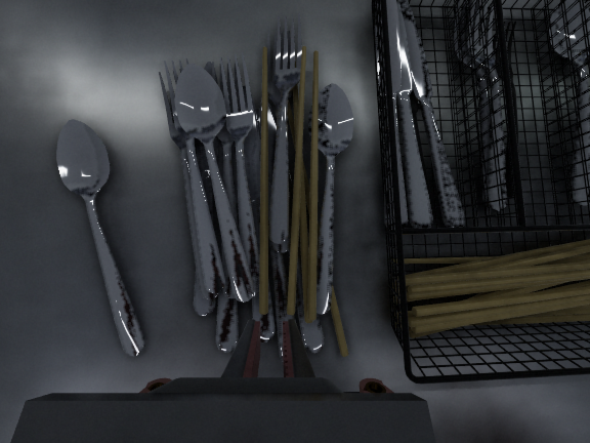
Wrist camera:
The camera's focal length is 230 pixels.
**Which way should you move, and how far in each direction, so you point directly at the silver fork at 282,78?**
0.7 cm right, 19.1 cm up.

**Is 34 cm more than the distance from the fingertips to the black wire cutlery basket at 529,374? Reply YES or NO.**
YES.

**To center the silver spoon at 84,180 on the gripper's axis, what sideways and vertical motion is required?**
15.5 cm left, 10.1 cm up.

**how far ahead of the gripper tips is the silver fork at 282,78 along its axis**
6.4 cm.

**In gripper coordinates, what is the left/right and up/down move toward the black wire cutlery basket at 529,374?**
16.2 cm right, 2.9 cm down.

